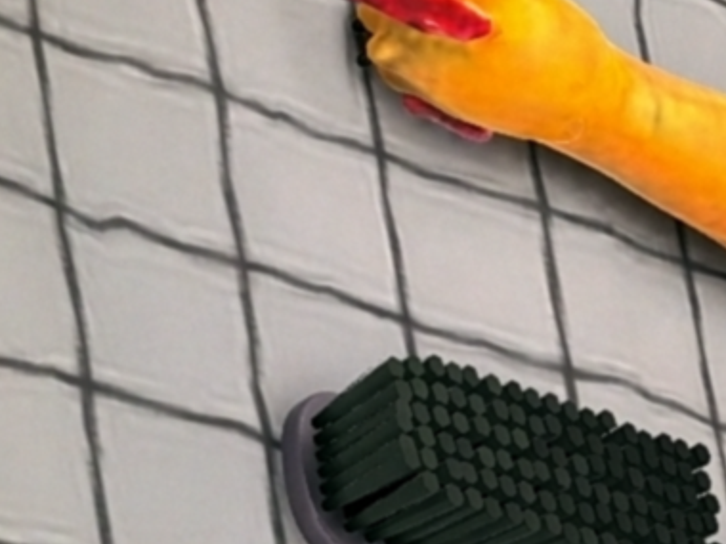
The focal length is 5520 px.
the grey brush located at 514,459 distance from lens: 1076 millimeters
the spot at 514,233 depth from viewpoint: 1154 millimeters
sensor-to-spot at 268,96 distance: 1112 millimeters
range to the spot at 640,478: 1094 millimeters
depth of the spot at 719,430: 1179 millimeters
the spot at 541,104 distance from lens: 1136 millimeters
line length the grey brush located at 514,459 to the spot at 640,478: 32 millimeters
